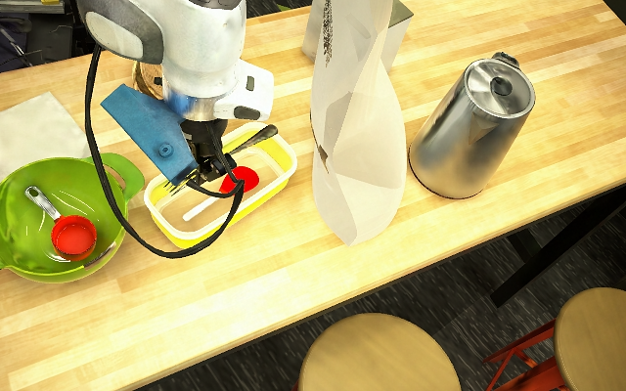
[INFO] the red measuring cup located at (81, 235) distance from lens (inches): 36.2
[INFO] closest to lens, the silver metal pitcher located at (461, 164) or the translucent bag located at (348, 99): translucent bag
[INFO] viewer distance to the surface at (624, 97) (inches): 51.8
[INFO] distance camera to the metal fork located at (250, 142) (inches): 37.2
[INFO] closer to viewer the surface at (168, 358) vs the surface at (546, 15): surface at (168, 358)
[INFO] the surface at (37, 105) depth value (inches): 40.9
[INFO] lens-to-surface at (621, 109) distance (inches): 50.9
